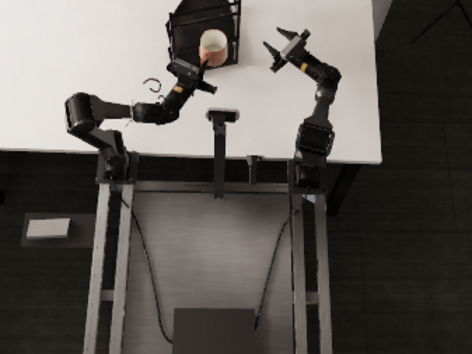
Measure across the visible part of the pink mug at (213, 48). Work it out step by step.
Real size ≈ 11.0 cm
Endpoints: (213, 29), (213, 65)
Apparent size = 65 - 29 = 36 px
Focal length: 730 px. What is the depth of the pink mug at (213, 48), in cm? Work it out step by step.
Distance = focal length · real size / apparent size = 730 · 11.0 / 36 = 223.1 cm
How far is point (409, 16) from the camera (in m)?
3.530
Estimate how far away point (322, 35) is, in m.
2.576
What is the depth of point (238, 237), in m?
2.255
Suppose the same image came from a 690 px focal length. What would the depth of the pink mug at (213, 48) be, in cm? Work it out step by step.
Distance = focal length · real size / apparent size = 690 · 11.0 / 36 = 210.8 cm
